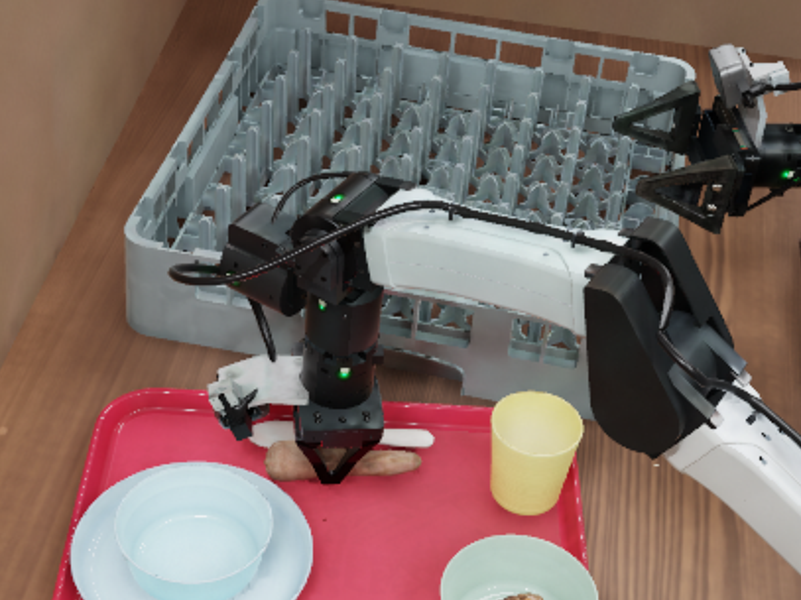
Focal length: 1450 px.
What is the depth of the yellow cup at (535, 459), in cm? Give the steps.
Real size ≈ 10.2 cm
Edges: (534, 514), (538, 391)
Size in the image = √((538 - 534)² + (514 - 391)²) = 123 px
Distance from the camera = focal length · real size / size in the image = 1450 · 10.2 / 123 = 120.2 cm
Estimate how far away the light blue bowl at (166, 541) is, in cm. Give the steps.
Real size ≈ 12.1 cm
Edges: (130, 566), (265, 499)
Size in the image = √((265 - 130)² + (566 - 499)²) = 151 px
Distance from the camera = focal length · real size / size in the image = 1450 · 12.1 / 151 = 116.2 cm
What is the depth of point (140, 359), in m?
1.32
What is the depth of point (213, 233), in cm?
134.0
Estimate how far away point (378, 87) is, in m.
1.67
